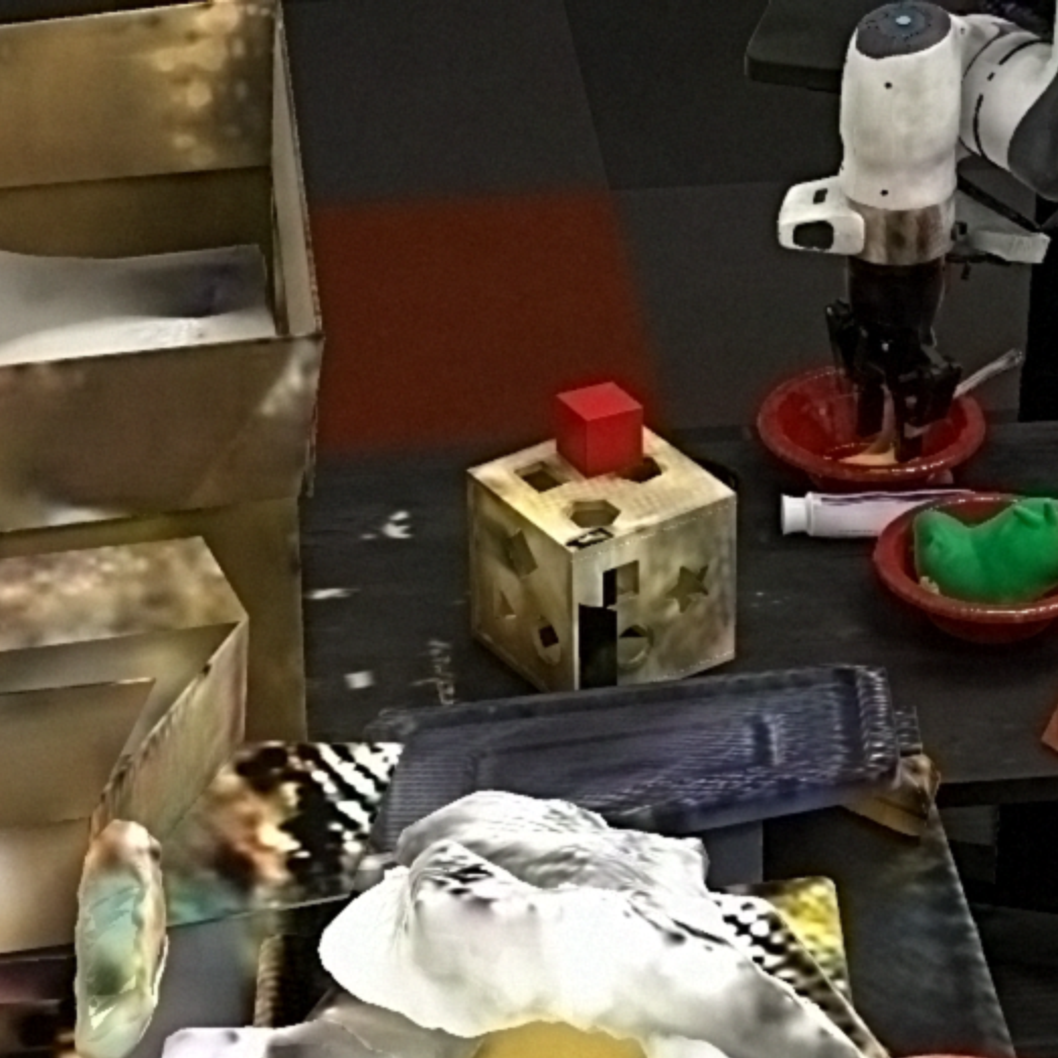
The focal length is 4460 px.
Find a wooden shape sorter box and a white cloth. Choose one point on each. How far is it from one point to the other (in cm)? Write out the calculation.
Wooden shape sorter box: pixel (646, 514), depth ≈ 319.3 cm
White cloth: pixel (470, 917), depth ≈ 255.0 cm
Difference in the image plane ≈ 32.3 cm
Depth difference = 319.3 - 255.0 = 64.3 cm
Straight-line distance = sqrt(difference in the image plane^2 + depth difference^2) = sqrt(32.3^2 + 64.3^2) = 72.0 cm
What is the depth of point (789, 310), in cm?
523.6
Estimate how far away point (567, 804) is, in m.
2.779
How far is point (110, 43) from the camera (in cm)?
328.1
